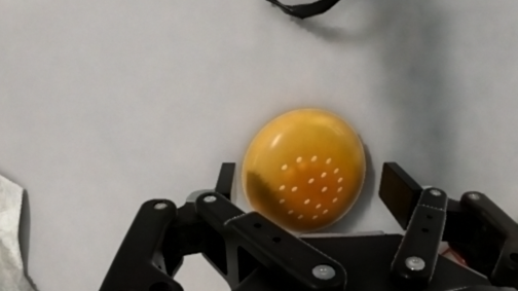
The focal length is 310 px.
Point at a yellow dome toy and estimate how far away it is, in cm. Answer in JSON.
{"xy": [295, 149], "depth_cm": 15.6}
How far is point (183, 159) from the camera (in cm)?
17.4
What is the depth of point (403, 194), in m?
0.134
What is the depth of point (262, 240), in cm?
8.3
